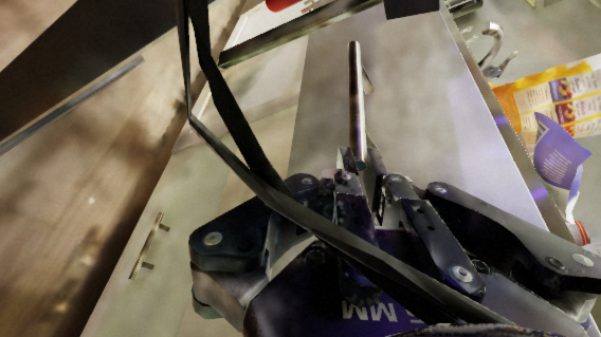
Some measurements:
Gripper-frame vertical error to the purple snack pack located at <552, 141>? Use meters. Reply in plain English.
The gripper's vertical error to the purple snack pack located at <552, 141>, expressed in its own frame, is 0.026 m down.
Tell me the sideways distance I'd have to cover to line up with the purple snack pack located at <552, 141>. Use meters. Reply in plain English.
With respect to the gripper tips, the lateral displacement of the purple snack pack located at <552, 141> is 0.214 m to the right.
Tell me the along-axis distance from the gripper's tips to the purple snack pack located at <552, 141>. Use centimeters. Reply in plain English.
The forward offset of the purple snack pack located at <552, 141> from the gripper's fingertips along the approach axis is 10.5 cm.
